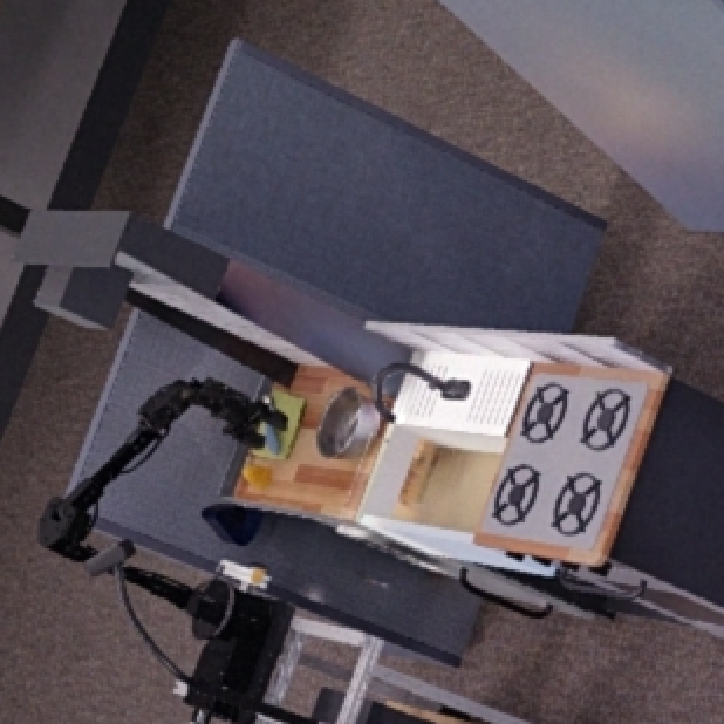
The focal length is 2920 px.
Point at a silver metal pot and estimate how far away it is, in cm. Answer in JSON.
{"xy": [343, 432], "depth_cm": 457.4}
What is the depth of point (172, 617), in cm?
590.4
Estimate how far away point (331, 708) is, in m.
4.48
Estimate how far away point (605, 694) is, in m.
4.71
